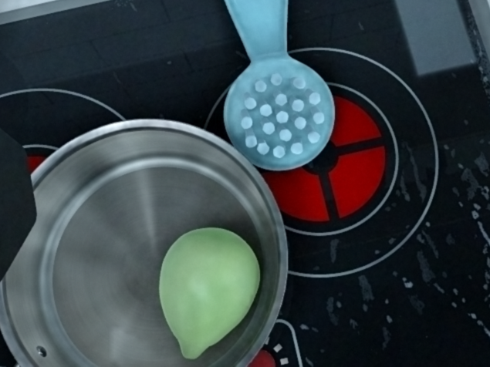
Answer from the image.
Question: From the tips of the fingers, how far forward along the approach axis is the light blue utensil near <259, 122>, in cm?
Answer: about 14.5 centimetres

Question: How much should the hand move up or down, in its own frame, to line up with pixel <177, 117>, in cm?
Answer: down: 6.0 centimetres

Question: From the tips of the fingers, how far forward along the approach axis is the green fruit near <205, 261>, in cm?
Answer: about 9.5 centimetres

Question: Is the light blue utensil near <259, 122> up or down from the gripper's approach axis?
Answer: down

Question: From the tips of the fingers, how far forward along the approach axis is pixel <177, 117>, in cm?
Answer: about 16.2 centimetres

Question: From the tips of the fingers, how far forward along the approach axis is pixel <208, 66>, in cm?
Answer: about 17.6 centimetres

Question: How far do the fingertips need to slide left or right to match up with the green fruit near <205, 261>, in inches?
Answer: left: 0.8 inches

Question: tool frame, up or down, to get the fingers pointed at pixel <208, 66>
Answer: down

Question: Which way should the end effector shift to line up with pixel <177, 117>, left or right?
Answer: left

